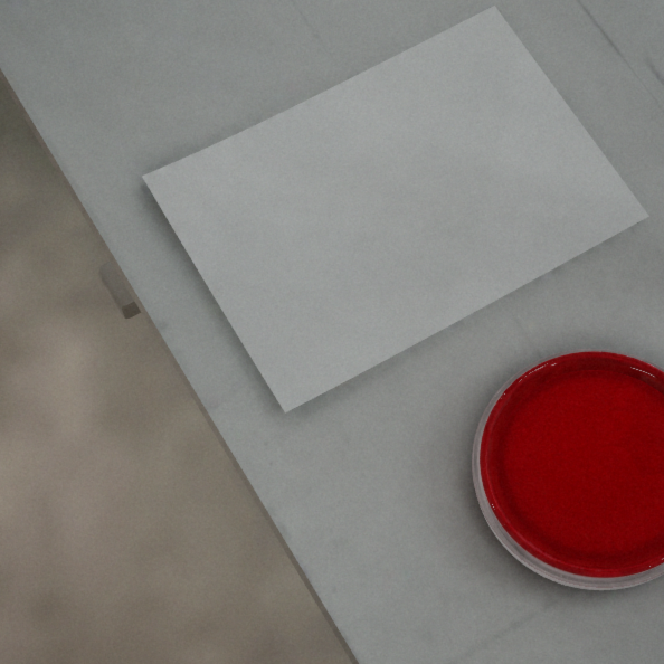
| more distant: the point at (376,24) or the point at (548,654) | The point at (376,24). |
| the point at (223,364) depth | 0.600 metres. |
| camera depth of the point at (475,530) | 0.574 metres. |
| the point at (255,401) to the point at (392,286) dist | 0.063 metres. |
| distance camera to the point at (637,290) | 0.606 metres. |
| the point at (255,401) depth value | 0.594 metres. |
